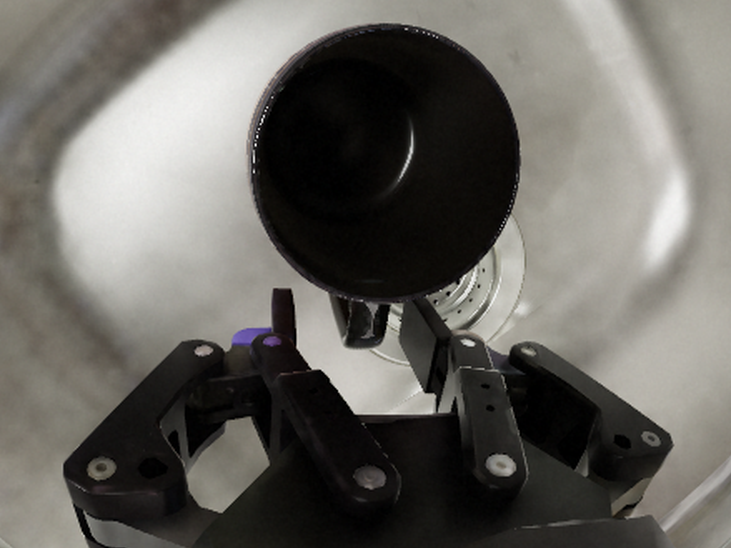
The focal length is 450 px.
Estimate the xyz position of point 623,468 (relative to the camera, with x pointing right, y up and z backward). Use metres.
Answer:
(0.062, -0.044, -0.088)

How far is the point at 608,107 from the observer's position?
245mm

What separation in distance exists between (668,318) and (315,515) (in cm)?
27.7

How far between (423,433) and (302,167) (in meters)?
0.162

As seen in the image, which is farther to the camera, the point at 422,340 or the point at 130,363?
the point at 130,363

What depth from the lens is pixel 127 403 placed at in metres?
0.085

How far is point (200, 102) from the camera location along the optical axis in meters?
0.207

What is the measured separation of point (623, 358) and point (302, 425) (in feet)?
0.813

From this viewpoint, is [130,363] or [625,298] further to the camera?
[625,298]

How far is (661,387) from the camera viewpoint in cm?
22.4

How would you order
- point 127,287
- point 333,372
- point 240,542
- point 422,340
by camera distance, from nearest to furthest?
point 240,542 < point 422,340 < point 127,287 < point 333,372

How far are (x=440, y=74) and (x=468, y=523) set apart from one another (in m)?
0.158

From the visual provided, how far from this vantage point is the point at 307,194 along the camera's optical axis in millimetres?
229

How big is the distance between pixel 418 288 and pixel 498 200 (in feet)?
0.135

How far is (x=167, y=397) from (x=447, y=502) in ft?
0.205

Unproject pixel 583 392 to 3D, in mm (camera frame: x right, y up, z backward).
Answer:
(60, -31, -112)

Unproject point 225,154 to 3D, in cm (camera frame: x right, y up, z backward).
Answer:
(-7.1, 6.2, -21.9)

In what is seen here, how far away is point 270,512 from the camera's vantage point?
7.0 cm

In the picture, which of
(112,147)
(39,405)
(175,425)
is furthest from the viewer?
(112,147)

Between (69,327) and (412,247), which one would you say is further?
(69,327)

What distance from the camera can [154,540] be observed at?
6.5 cm

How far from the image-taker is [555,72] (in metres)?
0.234

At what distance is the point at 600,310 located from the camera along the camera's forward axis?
0.913 feet
